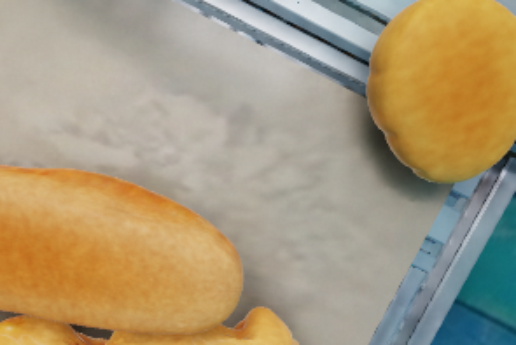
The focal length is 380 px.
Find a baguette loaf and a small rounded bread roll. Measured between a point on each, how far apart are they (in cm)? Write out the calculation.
Baguette loaf: at (13, 261), depth: about 15.9 cm
Small rounded bread roll: at (450, 79), depth: about 15.9 cm
Difference in the image plane: about 19.9 cm
Depth difference = 15.9 - 15.9 = 0.0 cm
Total distance = sqrt(difference in the image plane^2 + depth difference^2) = sqrt(19.9^2 + 0.0^2) = 19.9 cm
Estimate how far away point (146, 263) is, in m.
0.155
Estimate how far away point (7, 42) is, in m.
0.193
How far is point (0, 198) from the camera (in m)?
0.154
